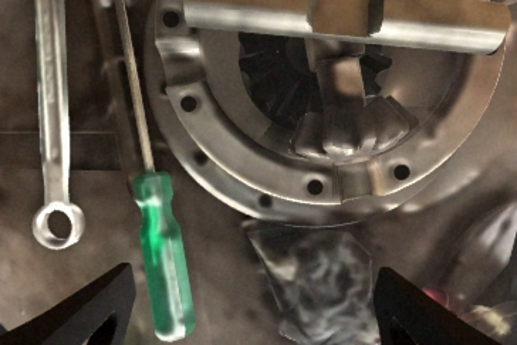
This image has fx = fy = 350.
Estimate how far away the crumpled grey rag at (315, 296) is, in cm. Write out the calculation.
Real size ≈ 6.3 cm
Endpoints: (278, 309), (371, 279)
Size in pixels = √((371 - 278)² + (309 - 279)²) = 98 px
Distance from the camera = focal length × real size / size in pixels = 350 × 6.3 / 98 = 22.5 cm
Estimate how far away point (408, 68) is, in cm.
20.6
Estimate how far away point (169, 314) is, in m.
0.219
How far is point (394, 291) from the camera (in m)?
0.097
